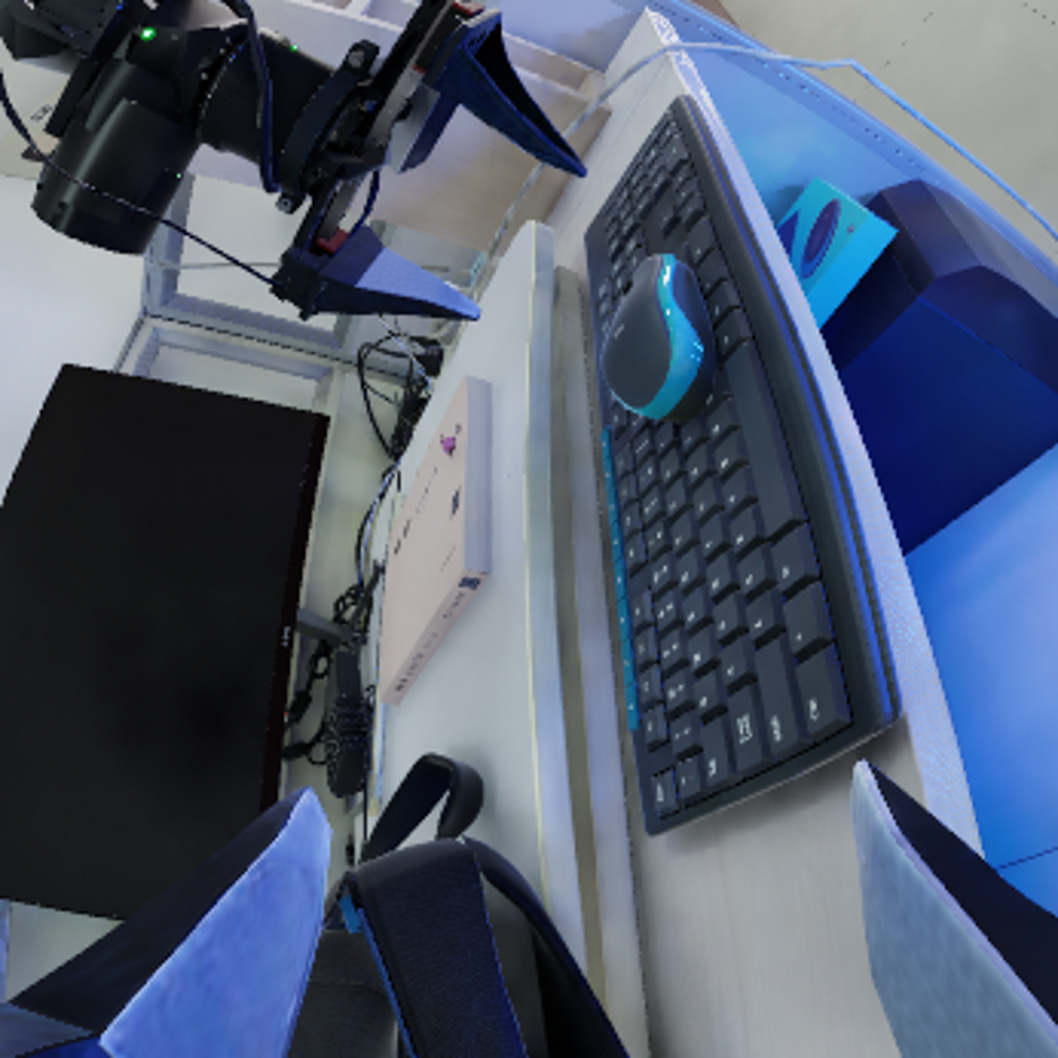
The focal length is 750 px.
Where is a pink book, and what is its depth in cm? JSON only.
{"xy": [457, 524], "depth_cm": 45.0}
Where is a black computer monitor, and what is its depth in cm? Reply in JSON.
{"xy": [126, 631], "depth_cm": 57.2}
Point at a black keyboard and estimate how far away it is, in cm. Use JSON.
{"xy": [775, 561], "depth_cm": 26.7}
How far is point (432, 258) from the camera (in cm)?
85.6
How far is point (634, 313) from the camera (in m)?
0.327
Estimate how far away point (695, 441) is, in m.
0.330
